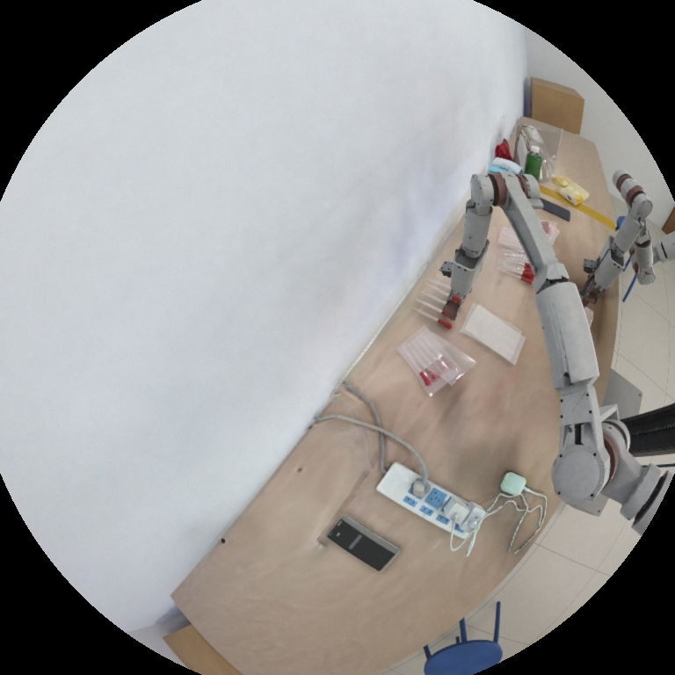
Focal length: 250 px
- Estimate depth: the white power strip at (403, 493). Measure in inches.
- Measured from the camera, the white power strip at (403, 493) is 17.0 in away.
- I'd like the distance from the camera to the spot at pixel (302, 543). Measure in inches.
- Relative to the camera, the spot at pixel (302, 543) sits at a depth of 18.2 in.
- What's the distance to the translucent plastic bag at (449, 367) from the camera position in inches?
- From where the picture was taken, the translucent plastic bag at (449, 367) is about 20.2 in away.
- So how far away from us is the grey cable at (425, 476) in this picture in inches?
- The distance from the camera to the grey cable at (425, 476) is 16.0 in.
